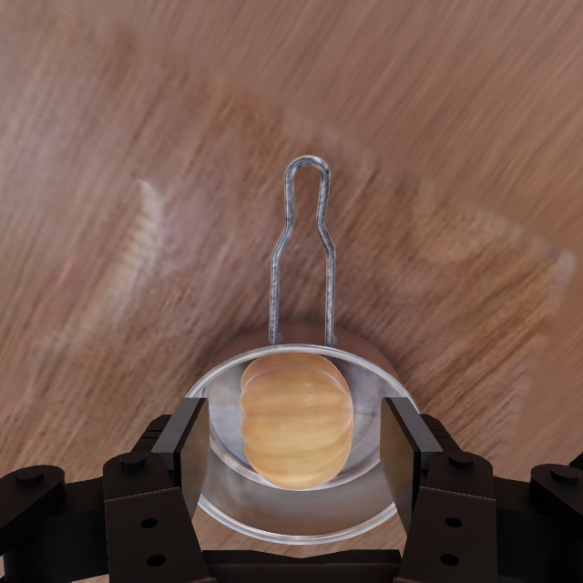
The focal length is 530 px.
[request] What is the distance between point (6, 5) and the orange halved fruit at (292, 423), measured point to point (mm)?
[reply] Straight line: 170mm.
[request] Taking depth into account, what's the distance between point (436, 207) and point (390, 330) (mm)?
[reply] Close to 53mm.
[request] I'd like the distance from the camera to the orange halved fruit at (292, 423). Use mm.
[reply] Roughly 199mm from the viewpoint.
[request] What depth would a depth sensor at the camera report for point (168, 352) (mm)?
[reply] Around 224mm.
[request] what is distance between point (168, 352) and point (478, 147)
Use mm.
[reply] Somewhere around 144mm.
